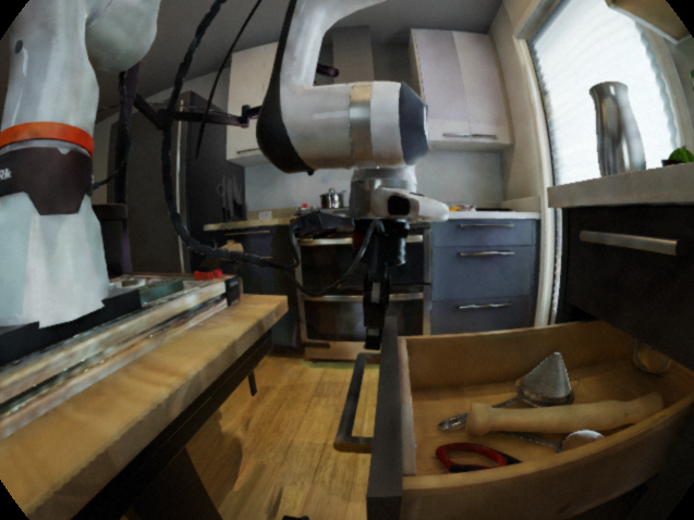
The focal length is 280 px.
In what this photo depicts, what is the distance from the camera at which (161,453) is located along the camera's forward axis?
15.4 centimetres

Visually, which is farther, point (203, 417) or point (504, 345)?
point (504, 345)

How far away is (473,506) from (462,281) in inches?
58.69

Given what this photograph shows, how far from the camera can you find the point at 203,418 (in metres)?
0.219

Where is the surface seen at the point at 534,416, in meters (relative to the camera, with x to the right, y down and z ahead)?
(0.212, 0.177, 0.237)

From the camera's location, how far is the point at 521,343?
36.0 cm

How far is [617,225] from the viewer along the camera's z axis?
0.241 metres

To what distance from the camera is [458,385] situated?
38.3 centimetres

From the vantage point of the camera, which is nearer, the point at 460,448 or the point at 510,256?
the point at 460,448

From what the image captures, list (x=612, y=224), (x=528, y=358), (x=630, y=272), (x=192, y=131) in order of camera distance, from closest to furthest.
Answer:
(x=630, y=272)
(x=612, y=224)
(x=528, y=358)
(x=192, y=131)

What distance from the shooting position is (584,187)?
28.7 centimetres

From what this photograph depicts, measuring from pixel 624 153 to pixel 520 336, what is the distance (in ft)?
1.038

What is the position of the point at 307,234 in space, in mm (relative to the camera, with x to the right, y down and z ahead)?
(-43, -28, 309)

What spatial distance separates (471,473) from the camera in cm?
13.9

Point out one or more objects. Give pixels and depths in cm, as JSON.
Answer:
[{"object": "shiny metal container", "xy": [622, 123], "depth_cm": 23.1}, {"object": "drawer", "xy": [502, 272], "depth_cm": 147.7}, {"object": "wooden rolling pin", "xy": [583, 412], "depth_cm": 21.0}]

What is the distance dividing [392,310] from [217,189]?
1.389m

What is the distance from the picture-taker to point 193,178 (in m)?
1.506

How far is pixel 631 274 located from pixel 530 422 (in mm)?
214
